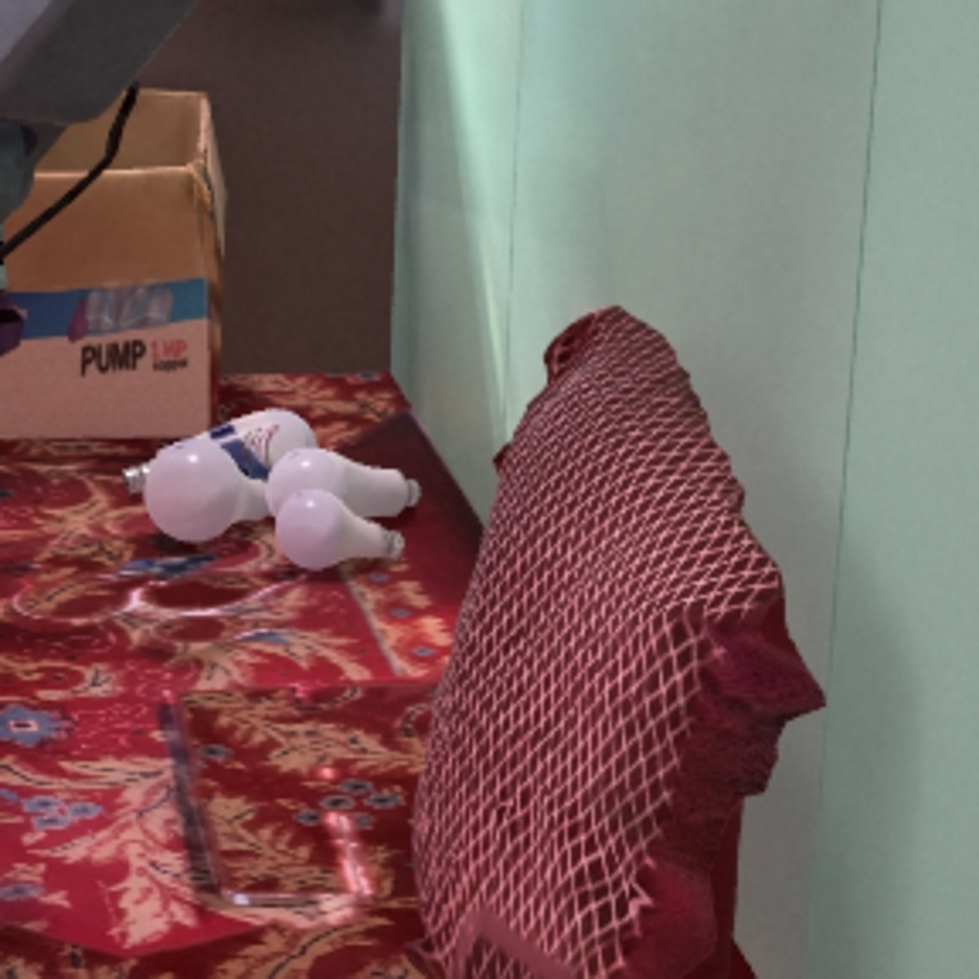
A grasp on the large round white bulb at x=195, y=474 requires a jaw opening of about 0.08m.
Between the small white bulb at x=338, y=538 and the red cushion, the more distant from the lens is the small white bulb.
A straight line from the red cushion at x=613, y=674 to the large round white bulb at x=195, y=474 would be 1.03m long.
